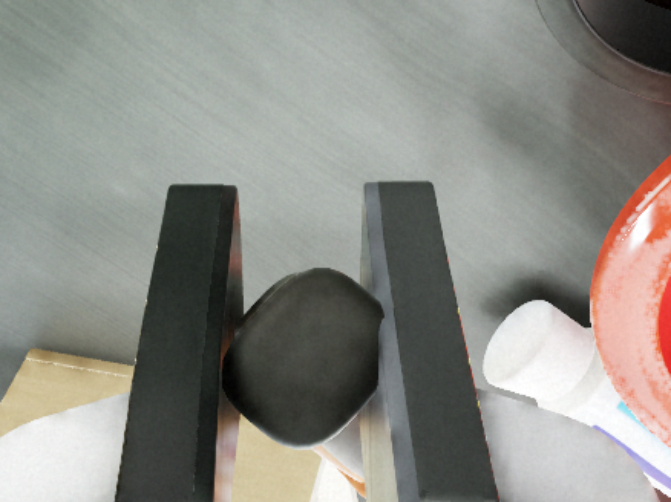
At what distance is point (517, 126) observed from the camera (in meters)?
0.244

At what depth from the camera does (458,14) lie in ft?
0.727

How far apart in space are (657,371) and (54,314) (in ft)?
0.822

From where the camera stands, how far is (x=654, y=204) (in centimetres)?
18.4

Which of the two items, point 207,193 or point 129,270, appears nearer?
point 207,193

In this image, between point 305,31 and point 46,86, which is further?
point 46,86

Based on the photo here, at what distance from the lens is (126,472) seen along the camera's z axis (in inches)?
2.51

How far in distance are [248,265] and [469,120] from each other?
0.355 feet

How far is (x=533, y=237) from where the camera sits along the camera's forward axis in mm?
276

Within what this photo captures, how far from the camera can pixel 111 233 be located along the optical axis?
32.9 centimetres

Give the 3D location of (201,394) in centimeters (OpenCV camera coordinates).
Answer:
(-1.0, 1.0, 6.9)

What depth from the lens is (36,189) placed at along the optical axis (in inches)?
12.61

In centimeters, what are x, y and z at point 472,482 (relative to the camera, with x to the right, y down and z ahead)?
(0.9, 1.5, 6.4)

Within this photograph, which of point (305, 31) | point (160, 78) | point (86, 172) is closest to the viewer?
point (305, 31)

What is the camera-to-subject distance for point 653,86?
0.223 m

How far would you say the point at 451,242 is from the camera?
287 millimetres

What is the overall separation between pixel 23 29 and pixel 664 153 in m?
0.180

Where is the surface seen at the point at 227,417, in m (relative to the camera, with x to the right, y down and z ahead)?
(-0.010, 0.014, 0.082)

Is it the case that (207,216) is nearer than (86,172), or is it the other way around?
(207,216)

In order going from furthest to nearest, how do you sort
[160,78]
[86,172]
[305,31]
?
[86,172], [160,78], [305,31]

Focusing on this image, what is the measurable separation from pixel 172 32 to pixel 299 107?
0.041 metres

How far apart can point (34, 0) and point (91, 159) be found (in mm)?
63
